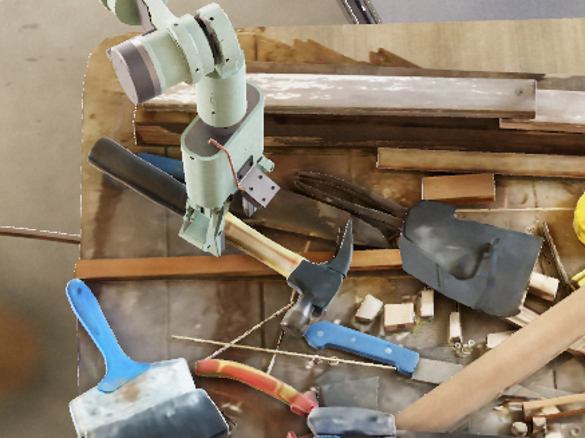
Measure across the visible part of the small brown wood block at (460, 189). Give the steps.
Real span ≈ 7.4 cm
Opposite edges: (423, 192), (495, 187)
Apparent span = √((495 - 423)² + (192 - 187)²) = 72 px
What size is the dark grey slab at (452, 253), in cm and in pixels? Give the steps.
Real span ≈ 13.8 cm
Opposite edges: (400, 235), (529, 281)
Apparent span = √((529 - 400)² + (281 - 235)²) = 137 px
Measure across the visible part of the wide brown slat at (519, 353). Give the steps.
Real span ≈ 4.3 cm
Opposite edges: (508, 337), (532, 372)
Apparent span = √((532 - 508)² + (372 - 337)²) = 42 px
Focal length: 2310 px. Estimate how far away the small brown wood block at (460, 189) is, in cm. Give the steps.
Depth = focal length × real span / apparent span = 2310 × 7.4 / 72 = 237.4 cm
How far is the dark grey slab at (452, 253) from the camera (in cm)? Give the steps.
Depth = focal length × real span / apparent span = 2310 × 13.8 / 137 = 232.7 cm
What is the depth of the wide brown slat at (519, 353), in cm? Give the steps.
Depth = focal length × real span / apparent span = 2310 × 4.3 / 42 = 236.5 cm
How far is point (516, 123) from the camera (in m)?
2.364
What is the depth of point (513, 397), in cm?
225.9
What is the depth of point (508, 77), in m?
2.411
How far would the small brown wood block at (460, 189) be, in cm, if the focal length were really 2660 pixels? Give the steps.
Depth = focal length × real span / apparent span = 2660 × 7.4 / 72 = 273.4 cm
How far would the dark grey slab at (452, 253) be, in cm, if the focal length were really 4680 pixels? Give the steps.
Depth = focal length × real span / apparent span = 4680 × 13.8 / 137 = 471.4 cm
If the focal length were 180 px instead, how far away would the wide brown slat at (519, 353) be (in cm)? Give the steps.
Depth = focal length × real span / apparent span = 180 × 4.3 / 42 = 18.4 cm
